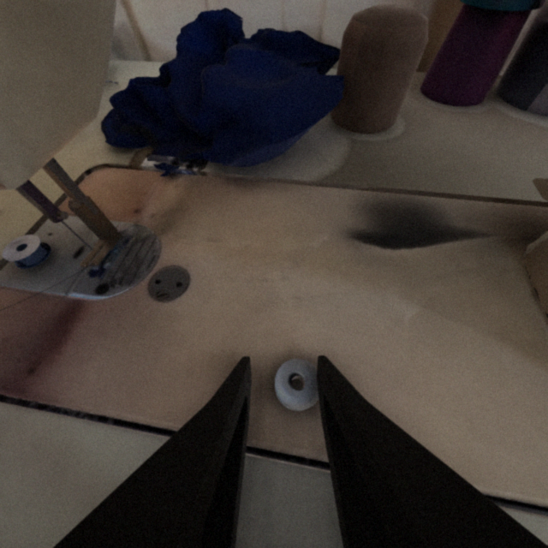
Query: How far does the camera sit from the beige-brown thread spool at (385,80)?
[1] 0.286 m [2] 0.189 m [3] 0.126 m [4] 0.083 m
Result: 2
Query: Is the distance from the camera to the blue thread bobbin at (33,248) smaller than the distance from the camera to the bluish-white bobbin at (291,396)?
[1] No [2] Yes
Result: 1
Query: Which lies at the greater depth: pixel (218,39) or pixel (533,384)?
[1] pixel (533,384) [2] pixel (218,39)
Result: 2
Query: Please estimate how far the bluish-white bobbin at (291,396) lies from pixel (274,105).
[1] 0.337 m [2] 0.600 m [3] 1.070 m [4] 0.189 m
Result: 4
Query: I want to know how far the beige-brown thread spool at (385,80) is from the blue thread bobbin at (33,248).
[1] 0.155 m [2] 0.279 m [3] 0.505 m [4] 0.912 m
Result: 2
